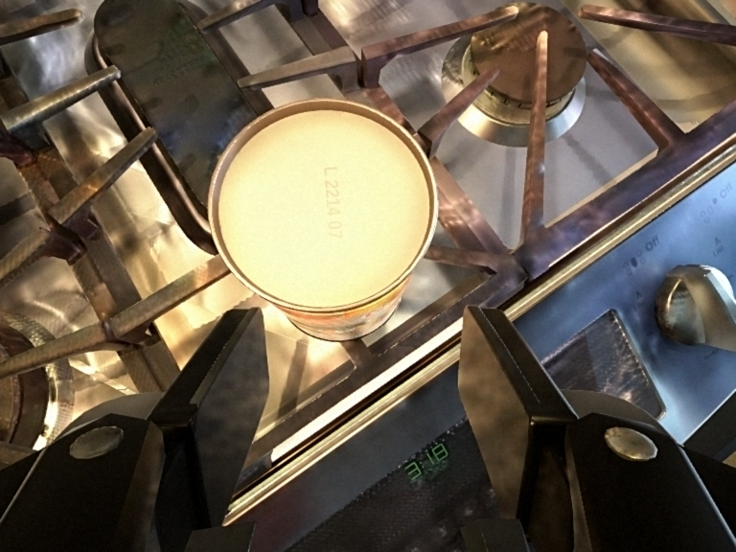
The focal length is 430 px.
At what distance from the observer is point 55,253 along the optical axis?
0.844ft

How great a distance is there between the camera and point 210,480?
5.8 centimetres

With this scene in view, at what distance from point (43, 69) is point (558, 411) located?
464 mm

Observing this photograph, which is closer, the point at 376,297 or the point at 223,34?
the point at 376,297

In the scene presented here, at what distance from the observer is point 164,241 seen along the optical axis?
1.064 feet

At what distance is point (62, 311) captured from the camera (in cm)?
30.9

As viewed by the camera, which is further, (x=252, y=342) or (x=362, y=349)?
(x=362, y=349)

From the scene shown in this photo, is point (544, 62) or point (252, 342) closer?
point (252, 342)

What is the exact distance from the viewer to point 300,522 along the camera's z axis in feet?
0.754

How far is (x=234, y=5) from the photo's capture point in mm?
289

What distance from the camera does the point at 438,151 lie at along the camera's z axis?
348mm

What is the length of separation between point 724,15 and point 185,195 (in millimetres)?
457

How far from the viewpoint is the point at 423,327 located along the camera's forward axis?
0.239 m

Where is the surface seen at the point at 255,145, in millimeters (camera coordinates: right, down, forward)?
(-39, -45, 148)

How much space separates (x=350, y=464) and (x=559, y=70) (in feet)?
1.034

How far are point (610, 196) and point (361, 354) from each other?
0.179 meters

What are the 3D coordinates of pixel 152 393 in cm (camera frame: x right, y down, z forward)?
(-3.2, 1.8, 6.4)
